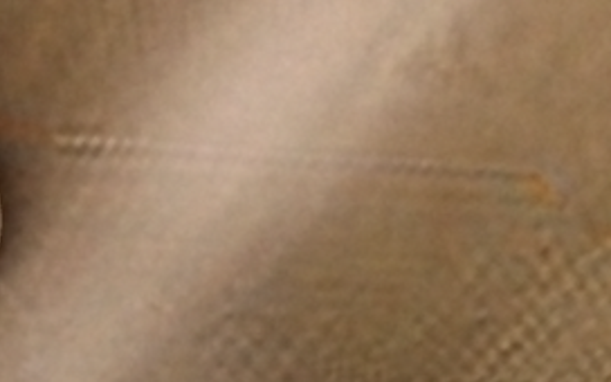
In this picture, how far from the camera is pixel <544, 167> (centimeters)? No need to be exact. It's about 13 cm away.
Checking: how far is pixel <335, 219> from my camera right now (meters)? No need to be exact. About 0.13 m from the camera.
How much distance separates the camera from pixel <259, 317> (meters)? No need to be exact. Its depth is about 0.14 m.
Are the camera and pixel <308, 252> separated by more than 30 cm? no
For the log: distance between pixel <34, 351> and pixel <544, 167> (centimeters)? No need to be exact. The distance is about 9 cm.
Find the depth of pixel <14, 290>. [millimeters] The depth is 144 mm.
